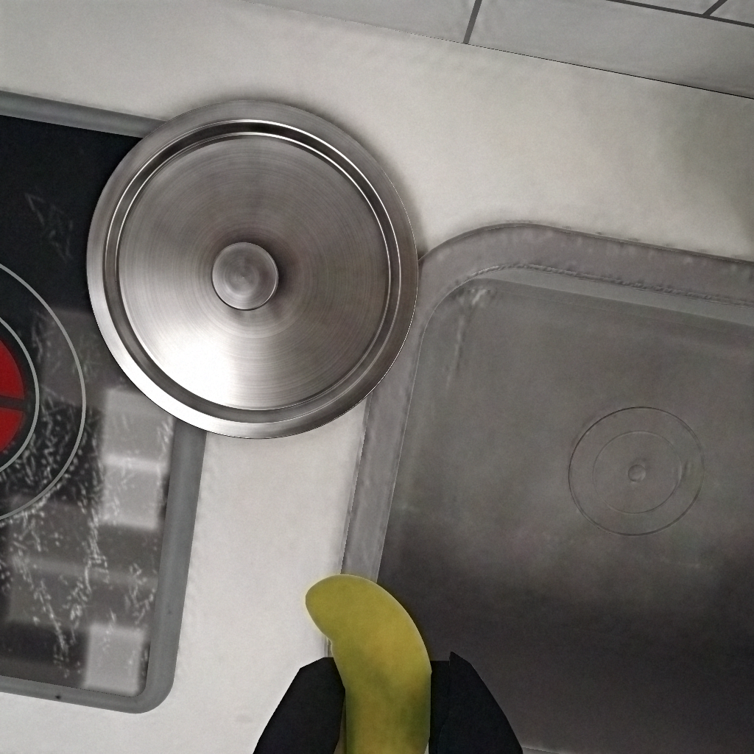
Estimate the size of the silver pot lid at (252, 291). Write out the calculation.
Physical size ~ 9.9 cm
Edges: (252, 100), (252, 438)
Apparent size = 438 - 100 = 338 px
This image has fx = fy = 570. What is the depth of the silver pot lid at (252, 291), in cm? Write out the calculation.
Depth = focal length * physical size / apparent size = 570 * 9.9 / 338 = 16.7 cm
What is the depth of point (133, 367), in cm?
17.3
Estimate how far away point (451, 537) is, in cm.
26.1
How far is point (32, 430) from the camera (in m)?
0.180
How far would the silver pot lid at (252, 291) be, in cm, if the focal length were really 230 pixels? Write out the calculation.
Depth = focal length * physical size / apparent size = 230 * 9.9 / 338 = 6.7 cm
